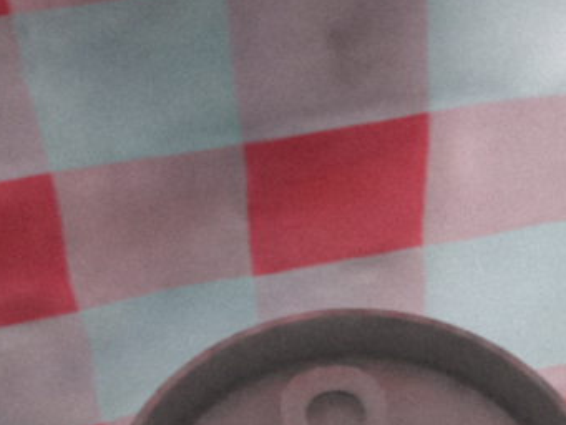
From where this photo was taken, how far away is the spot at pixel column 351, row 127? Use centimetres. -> About 27.7 centimetres.
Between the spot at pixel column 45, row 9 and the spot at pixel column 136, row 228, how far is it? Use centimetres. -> About 5.8 centimetres.
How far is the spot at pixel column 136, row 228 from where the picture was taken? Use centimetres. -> About 28.4 centimetres.
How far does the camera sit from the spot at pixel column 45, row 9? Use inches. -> About 9.7 inches.
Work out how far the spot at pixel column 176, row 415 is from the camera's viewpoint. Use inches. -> About 5.7 inches.
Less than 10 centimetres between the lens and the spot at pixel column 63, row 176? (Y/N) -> N.
